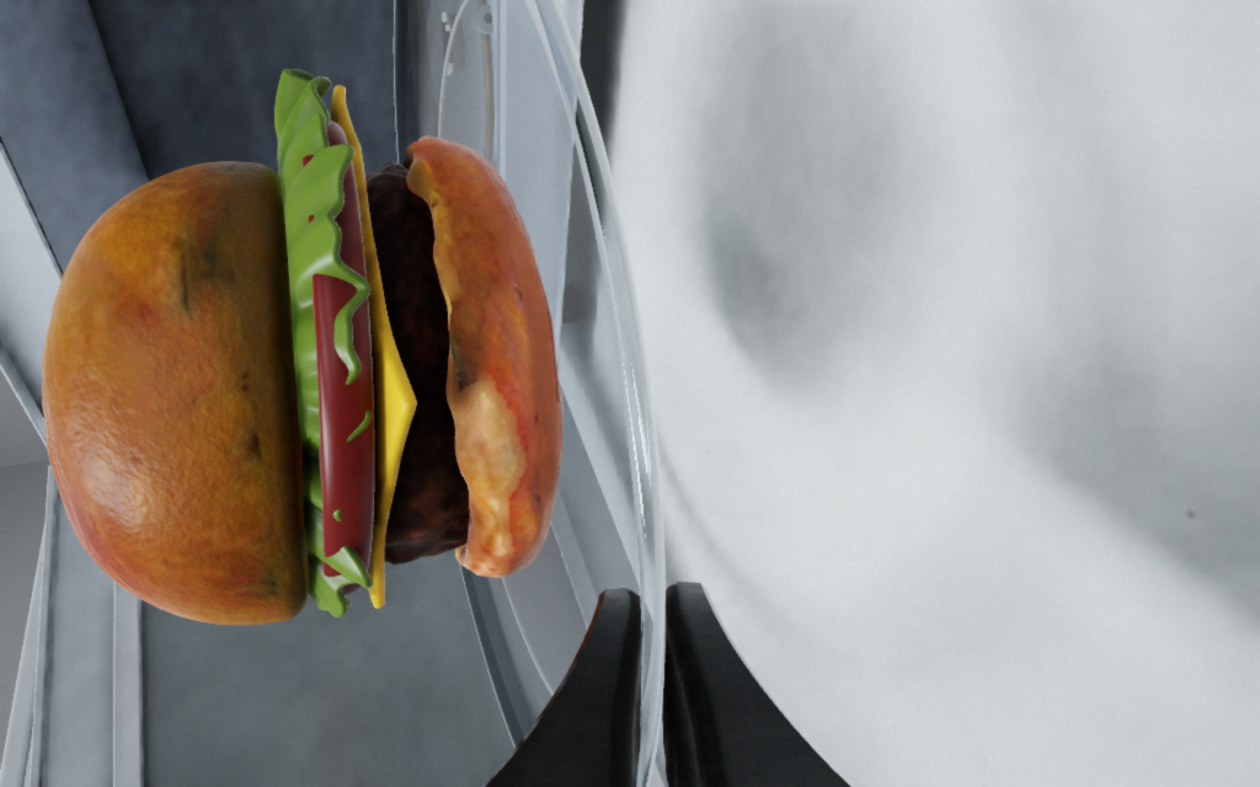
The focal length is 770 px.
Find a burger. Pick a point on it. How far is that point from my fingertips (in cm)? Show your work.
Where the fingertips would meet: at (653, 632), depth ≈ 12.8 cm
Burger: at (396, 304), depth ≈ 14.6 cm
Ahead = object depth − fingertip depth = 14.6 − 12.8 = 1.8 cm
Right of the fingertips ≈ -4.8 cm
Down from the fingertips ≈ -5.7 cm
Distance = √(ahead² + right² + down²) = √(1.8² + (-4.8)² + (-5.7)²) = 7.7 cm
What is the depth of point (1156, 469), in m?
0.14
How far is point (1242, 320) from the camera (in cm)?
11.8
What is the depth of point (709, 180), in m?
0.27
